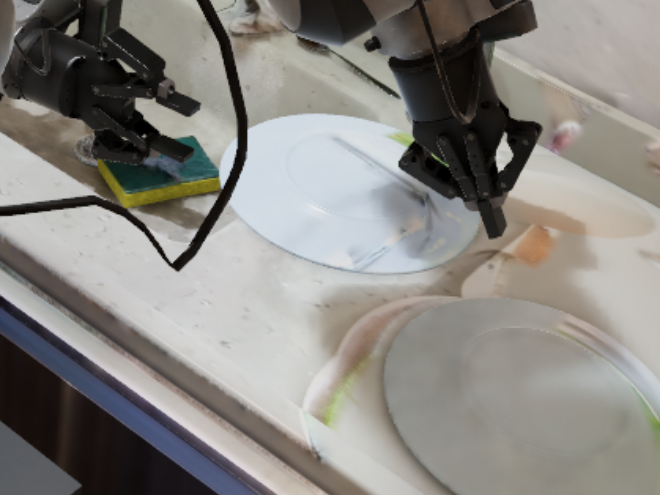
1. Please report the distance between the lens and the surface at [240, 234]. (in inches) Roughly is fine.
37 inches.
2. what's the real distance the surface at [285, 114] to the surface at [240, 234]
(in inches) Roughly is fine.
12 inches.
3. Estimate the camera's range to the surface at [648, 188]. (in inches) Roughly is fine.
44 inches.
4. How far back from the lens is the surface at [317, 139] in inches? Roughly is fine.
42 inches.
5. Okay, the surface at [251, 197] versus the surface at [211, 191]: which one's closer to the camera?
The surface at [251, 197].
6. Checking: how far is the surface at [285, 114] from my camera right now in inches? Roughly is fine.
47 inches.
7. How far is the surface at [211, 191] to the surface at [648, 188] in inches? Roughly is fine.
18 inches.
